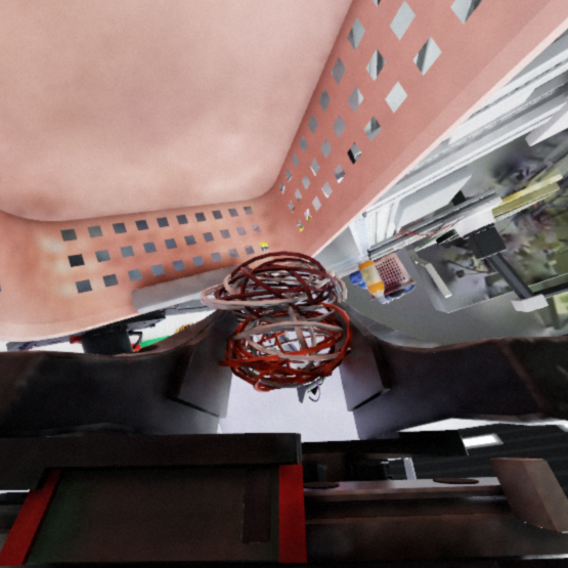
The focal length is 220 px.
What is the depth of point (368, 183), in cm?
13.2
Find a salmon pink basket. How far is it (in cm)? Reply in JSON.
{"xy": [139, 52], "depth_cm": 9.4}
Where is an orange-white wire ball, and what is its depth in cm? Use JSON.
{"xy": [273, 309], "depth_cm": 11.2}
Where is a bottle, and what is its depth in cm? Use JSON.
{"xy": [367, 274], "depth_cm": 92.5}
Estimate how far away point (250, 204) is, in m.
0.221
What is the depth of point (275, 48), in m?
0.111
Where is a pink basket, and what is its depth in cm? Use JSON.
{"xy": [402, 284], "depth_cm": 98.3}
